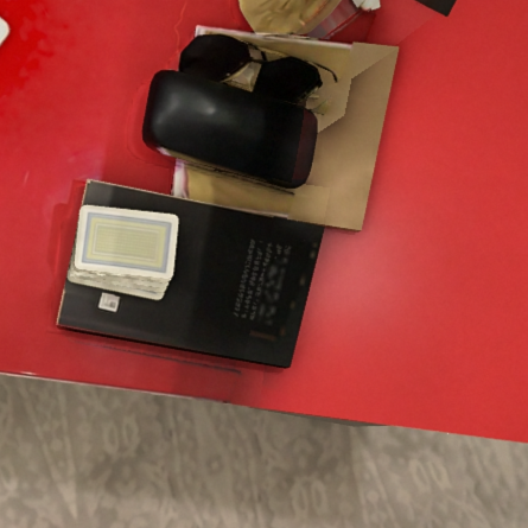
How long is the black glasses case at (256, 128) from one end to the other (cm)? Tell me briefly. -> Looks like 16 centimeters.
Planning a pinch grasp on the black glasses case at (256, 128): how wide is it (cm)? Tell me briefly. -> I'd put it at 7 centimeters.
Depth of the thick black book at (224, 306) from the viewer (cm)? Tell me briefly. -> I'd estimate 131 centimeters.
How far into the scene is the black glasses case at (256, 128), counting from the camera (cm)? Tell me briefly. -> 129 centimeters from the camera.
Based on this photo, what's the distance between the thick black book at (224, 306) and the black glasses case at (256, 128) (cm)? Tell me briefly. -> Around 16 centimeters, point to point.
